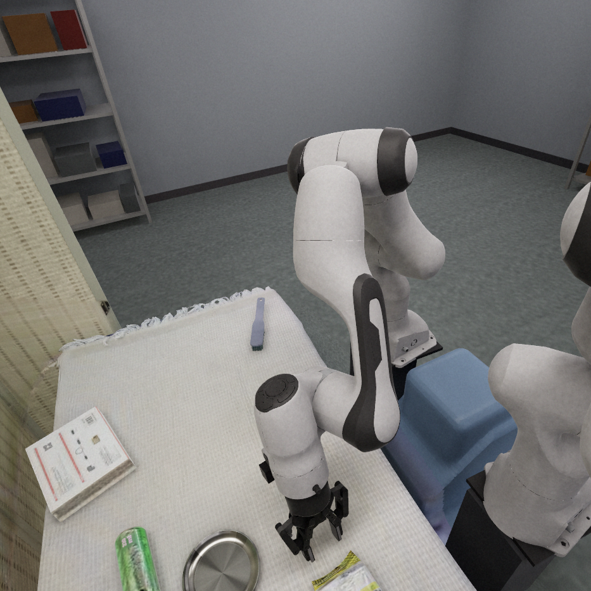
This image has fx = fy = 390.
Question: please estimate depth for the round silver container at column 226, row 573
Give it in inches.
Answer: 27.8 inches

Question: Now find how far the round silver container at column 226, row 573 is from the spot at pixel column 4, row 279. Give it in inches.
Answer: 40.8 inches

Question: Now find how far the spot at pixel column 72, row 259 is from the green can at column 137, row 543. Give it in inches.
Answer: 34.5 inches

Question: Determine whether the grey brush at column 256, row 346 is located at a distance greater than 19 inches from the camera. True or false?
Answer: true

Question: What's the distance between the grey brush at column 256, row 346 and the spot at pixel column 526, row 490? Give it in inches.
Answer: 28.7 inches

